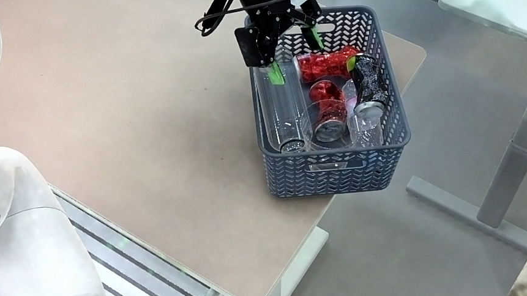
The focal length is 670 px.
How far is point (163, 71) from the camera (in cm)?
122.4
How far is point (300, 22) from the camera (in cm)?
99.4
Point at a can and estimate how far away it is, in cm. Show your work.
Location: (368, 71)
Opposite edges: (362, 53), (375, 119)
Size in pixels = √((375 - 362)² + (119 - 53)²) = 67 px
Real size ≈ 11.4 cm
Depth = focal length · real size / size in pixels = 670 · 11.4 / 67 = 114.0 cm
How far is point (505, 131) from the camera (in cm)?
225.3
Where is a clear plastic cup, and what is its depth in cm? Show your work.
Location: (319, 129)
Opposite edges: (300, 126), (362, 121)
Size in pixels = √((362 - 300)² + (126 - 121)²) = 62 px
Real size ≈ 9.5 cm
Depth = focal length · real size / size in pixels = 670 · 9.5 / 62 = 102.7 cm
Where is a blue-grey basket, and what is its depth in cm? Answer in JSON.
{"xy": [286, 181], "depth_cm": 101.7}
